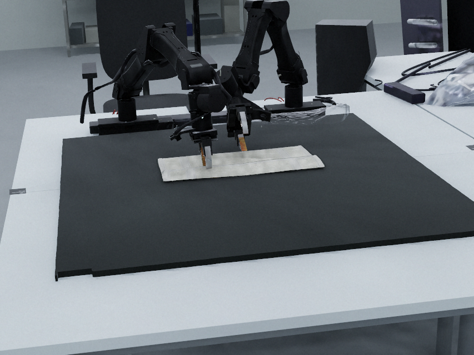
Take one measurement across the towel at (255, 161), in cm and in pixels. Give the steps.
Physical span ≈ 45.0 cm
Endpoints: (158, 170), (318, 156)
Apparent span = √((318 − 158)² + (170 − 156)²) = 161 px
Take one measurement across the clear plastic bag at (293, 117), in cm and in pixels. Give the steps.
Physical span ≈ 33.0 cm
Endpoints: (252, 122), (349, 112)
Apparent span = √((349 − 252)² + (122 − 112)²) = 98 px
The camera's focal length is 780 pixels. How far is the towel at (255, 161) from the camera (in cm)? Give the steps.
Distance = focal length × physical span / apparent span = 780 × 45.0 / 161 = 218.0 cm
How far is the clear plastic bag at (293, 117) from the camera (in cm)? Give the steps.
Distance = focal length × physical span / apparent span = 780 × 33.0 / 98 = 262.7 cm
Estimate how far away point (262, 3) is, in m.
2.420
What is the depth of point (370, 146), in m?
2.317
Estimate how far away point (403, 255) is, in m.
1.660
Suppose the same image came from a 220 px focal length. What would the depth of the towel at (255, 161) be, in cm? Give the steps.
Distance = focal length × physical span / apparent span = 220 × 45.0 / 161 = 61.5 cm
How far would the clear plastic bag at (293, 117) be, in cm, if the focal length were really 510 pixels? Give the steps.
Distance = focal length × physical span / apparent span = 510 × 33.0 / 98 = 171.7 cm
